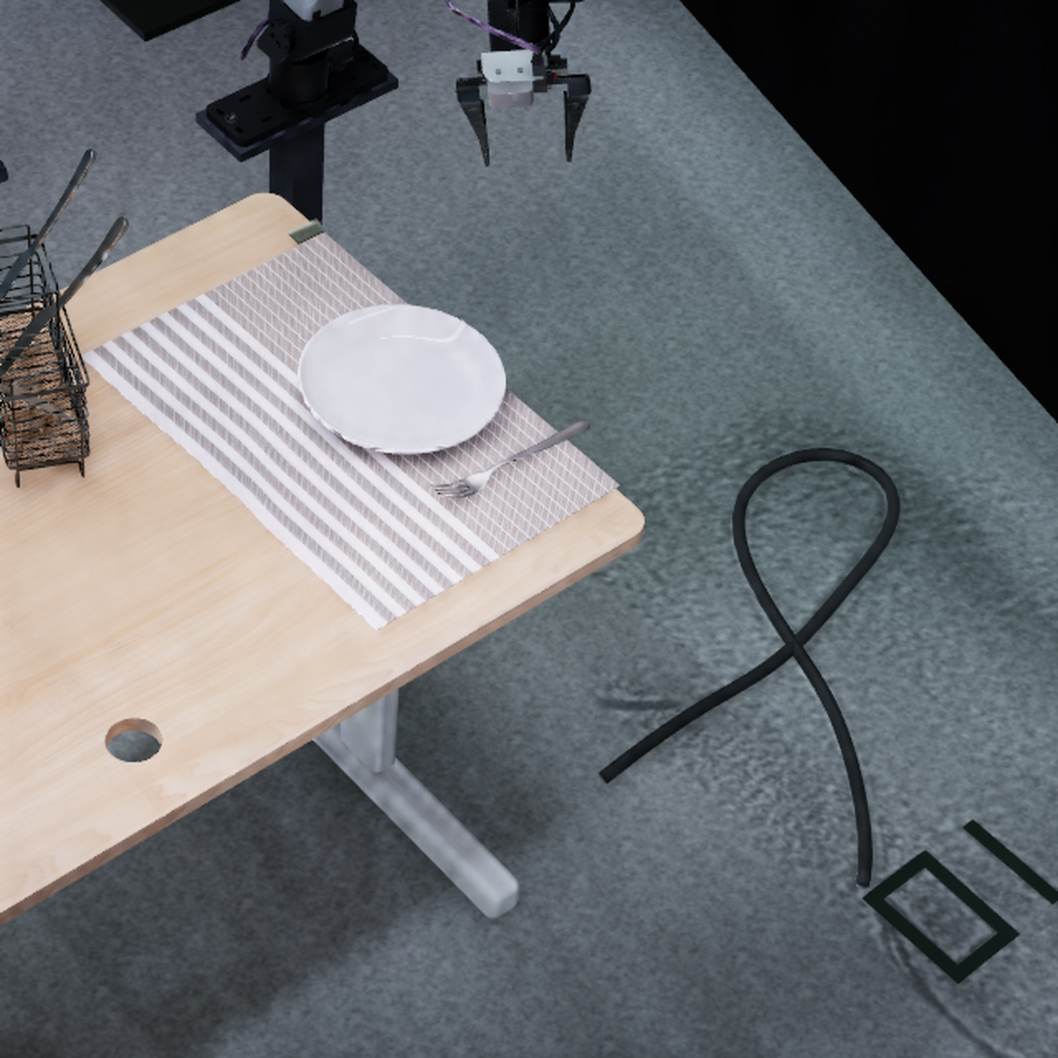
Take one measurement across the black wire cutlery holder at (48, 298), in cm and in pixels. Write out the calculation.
Physical size ≈ 21.8 cm
Opposite edges: (45, 247), (45, 467)
Apparent size = 467 − 247 = 220 px
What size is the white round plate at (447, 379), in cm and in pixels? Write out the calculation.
Physical size ≈ 20.3 cm
Opposite edges: (297, 379), (505, 379)
Apparent size = 505 − 297 = 208 px
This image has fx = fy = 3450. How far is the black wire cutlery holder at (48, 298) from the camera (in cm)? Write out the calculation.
Distance = focal length × physical size ÷ apparent size = 3450 × 21.8 ÷ 220 = 341.9 cm
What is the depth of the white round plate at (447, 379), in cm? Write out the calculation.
Distance = focal length × physical size ÷ apparent size = 3450 × 20.3 ÷ 208 = 336.7 cm
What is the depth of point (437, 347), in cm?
341.5
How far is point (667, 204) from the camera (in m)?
4.505
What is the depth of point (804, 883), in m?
3.758
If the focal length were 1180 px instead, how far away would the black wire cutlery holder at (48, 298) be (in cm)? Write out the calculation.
Distance = focal length × physical size ÷ apparent size = 1180 × 21.8 ÷ 220 = 116.9 cm
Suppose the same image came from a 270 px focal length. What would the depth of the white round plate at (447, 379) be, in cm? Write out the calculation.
Distance = focal length × physical size ÷ apparent size = 270 × 20.3 ÷ 208 = 26.4 cm
